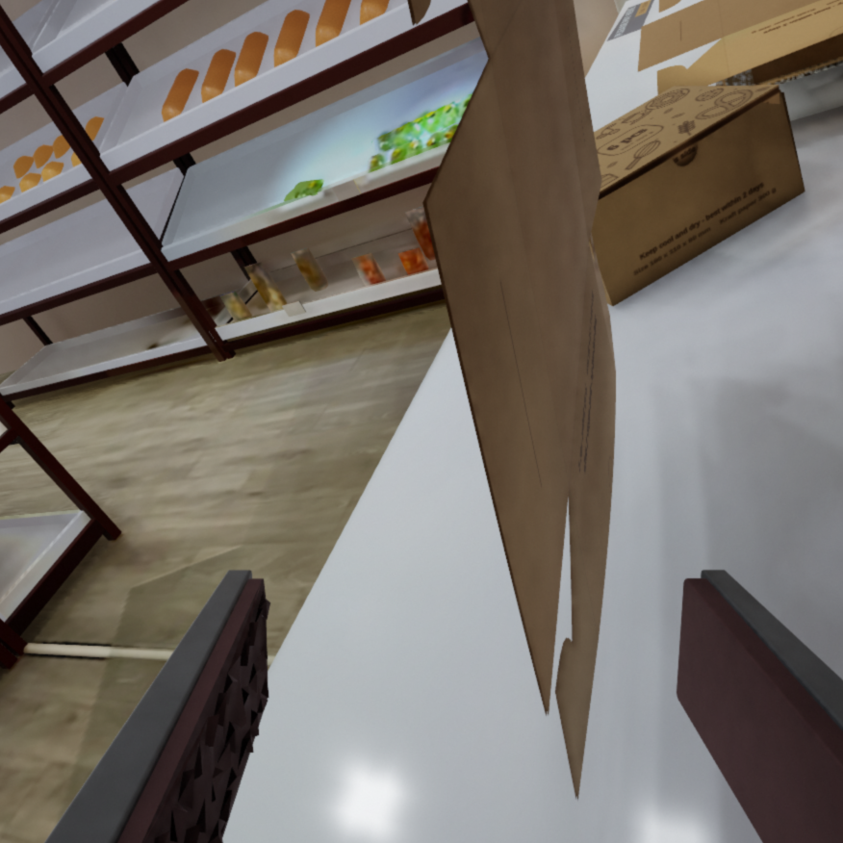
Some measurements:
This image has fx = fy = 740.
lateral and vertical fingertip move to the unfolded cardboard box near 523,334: 1.6cm right, then 3.8cm up
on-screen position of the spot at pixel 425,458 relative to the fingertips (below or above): above
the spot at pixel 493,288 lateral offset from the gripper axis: 0.6cm right
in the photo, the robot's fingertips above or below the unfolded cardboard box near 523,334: below
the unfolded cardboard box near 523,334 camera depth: 16.9cm
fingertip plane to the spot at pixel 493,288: 3.8cm
